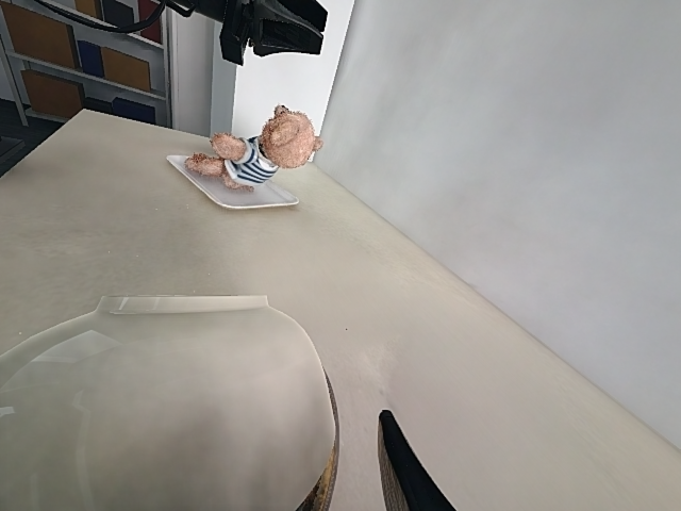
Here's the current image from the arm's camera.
<question>Between the brown teddy bear at pixel (x=291, y=144) and point (x=371, y=214), which is at greater depth?
(1) the brown teddy bear at pixel (x=291, y=144) (2) point (x=371, y=214)</question>
<answer>(2) point (x=371, y=214)</answer>
<question>i need the depth for point (x=534, y=240)
(1) 0.416 m (2) 0.725 m</question>
<answer>(1) 0.416 m</answer>
<question>Depth to point (x=679, y=111), please.
(1) 0.172 m (2) 0.923 m (3) 0.301 m (4) 0.527 m</question>
<answer>(3) 0.301 m</answer>
<question>In the actual world, the brown teddy bear at pixel (x=291, y=144) is how far from point (x=182, y=242)?
(1) 0.246 m (2) 1.174 m (3) 0.113 m (4) 0.538 m</question>
<answer>(1) 0.246 m</answer>
<question>Has point (x=631, y=14) got more than 0.2 m of space between it and the camera?
(1) Yes (2) No</question>
<answer>(1) Yes</answer>
<question>What's the camera depth reading for point (x=182, y=242)?
(1) 0.307 m (2) 0.478 m (3) 0.742 m</question>
<answer>(1) 0.307 m</answer>
<question>Report the depth difference of point (x=610, y=435) with respect to point (x=449, y=485).
(1) 0.205 m (2) 0.098 m</question>
<answer>(2) 0.098 m</answer>
<question>Distance of point (x=449, y=485) relative to point (x=610, y=435)?
(1) 0.136 m (2) 0.265 m</question>
<answer>(2) 0.265 m</answer>
